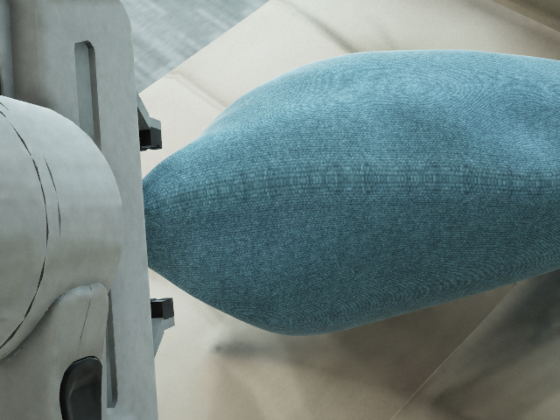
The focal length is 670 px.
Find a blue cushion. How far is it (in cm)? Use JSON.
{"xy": [367, 136], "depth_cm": 37.7}
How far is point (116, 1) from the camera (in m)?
0.291
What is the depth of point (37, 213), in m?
0.177
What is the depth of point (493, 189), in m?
0.375
